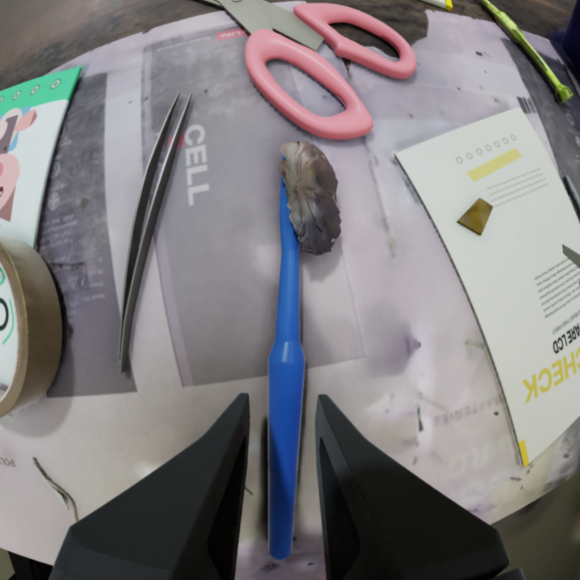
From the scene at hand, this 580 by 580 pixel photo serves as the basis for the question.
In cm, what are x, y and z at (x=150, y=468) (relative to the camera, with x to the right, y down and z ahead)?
(-6.9, 8.8, 13.0)

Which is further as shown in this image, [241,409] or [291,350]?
[291,350]

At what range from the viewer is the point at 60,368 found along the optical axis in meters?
0.13

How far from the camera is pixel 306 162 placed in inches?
4.58

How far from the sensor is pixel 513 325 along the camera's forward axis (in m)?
0.14

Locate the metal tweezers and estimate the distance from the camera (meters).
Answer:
(130, 294), 0.124 meters

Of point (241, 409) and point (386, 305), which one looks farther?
point (386, 305)

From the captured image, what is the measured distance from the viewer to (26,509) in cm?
12.6

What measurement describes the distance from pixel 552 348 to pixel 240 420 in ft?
0.56

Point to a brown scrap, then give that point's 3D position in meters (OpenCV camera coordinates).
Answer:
[473, 222], at (0.087, -0.032, 0.132)

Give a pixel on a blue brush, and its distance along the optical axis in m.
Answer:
[320, 221], 0.117 m

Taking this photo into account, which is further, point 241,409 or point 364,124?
point 364,124

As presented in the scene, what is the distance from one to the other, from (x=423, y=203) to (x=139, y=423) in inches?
6.60

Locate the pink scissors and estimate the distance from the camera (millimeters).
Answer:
[261, 50], 128 millimeters

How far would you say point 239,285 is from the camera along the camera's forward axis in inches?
5.25

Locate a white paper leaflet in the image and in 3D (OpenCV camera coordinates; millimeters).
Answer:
(553, 323), at (147, 18, 136)

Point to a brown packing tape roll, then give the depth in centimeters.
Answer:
(38, 323), 10.8 centimeters

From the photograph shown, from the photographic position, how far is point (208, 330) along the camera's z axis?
0.13 m

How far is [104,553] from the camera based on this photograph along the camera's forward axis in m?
0.03

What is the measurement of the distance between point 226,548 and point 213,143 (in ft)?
0.51

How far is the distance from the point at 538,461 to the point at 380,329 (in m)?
0.15

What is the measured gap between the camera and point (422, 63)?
139 mm

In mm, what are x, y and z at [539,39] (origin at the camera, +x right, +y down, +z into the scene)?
(202, -203, 144)
